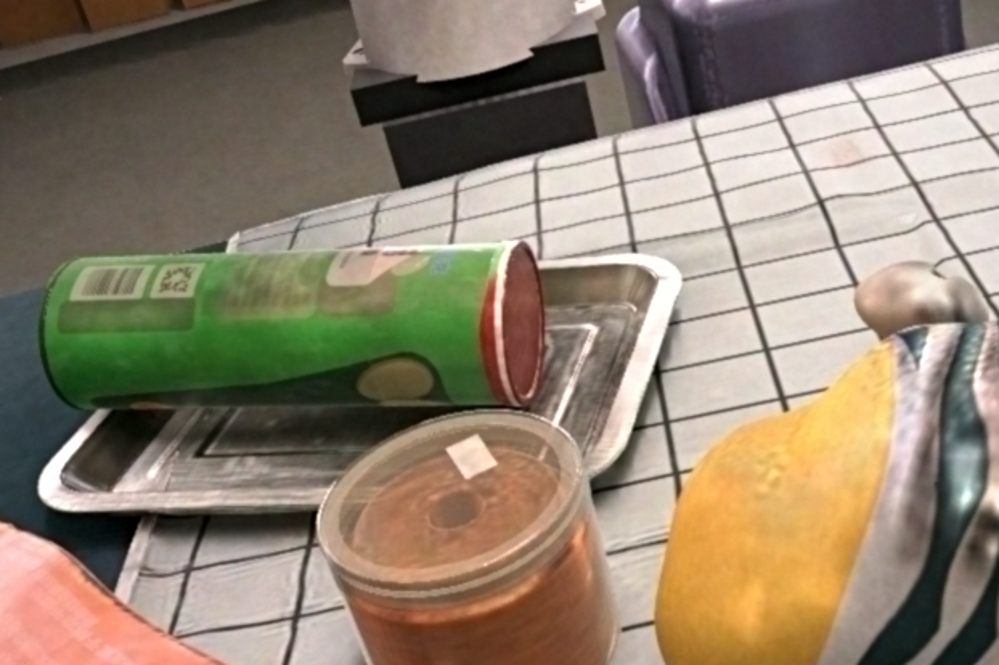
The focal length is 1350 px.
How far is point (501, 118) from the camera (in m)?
0.913
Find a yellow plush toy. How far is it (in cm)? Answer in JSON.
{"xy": [805, 548], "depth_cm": 33.3}
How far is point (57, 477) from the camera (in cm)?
56.2
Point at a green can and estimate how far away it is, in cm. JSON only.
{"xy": [405, 354], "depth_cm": 53.2}
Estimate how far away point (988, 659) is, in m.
0.309
